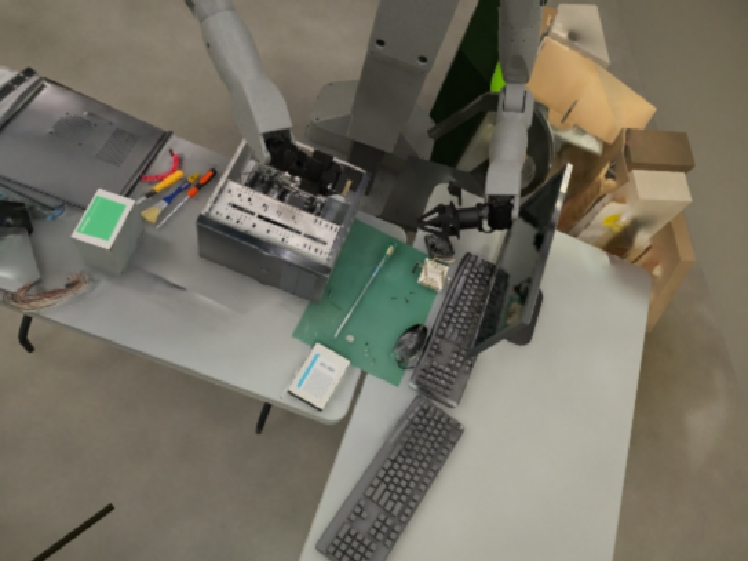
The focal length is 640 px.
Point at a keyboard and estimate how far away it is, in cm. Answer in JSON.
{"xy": [386, 503], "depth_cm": 152.5}
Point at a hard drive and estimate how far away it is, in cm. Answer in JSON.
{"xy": [313, 386], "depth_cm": 158.8}
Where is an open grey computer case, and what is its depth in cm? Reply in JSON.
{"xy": [263, 239], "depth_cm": 154.2}
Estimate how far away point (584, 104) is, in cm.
217.3
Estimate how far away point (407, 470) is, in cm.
157.1
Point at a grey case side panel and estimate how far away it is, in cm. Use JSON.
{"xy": [104, 148], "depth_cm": 170.5}
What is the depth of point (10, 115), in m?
1.673
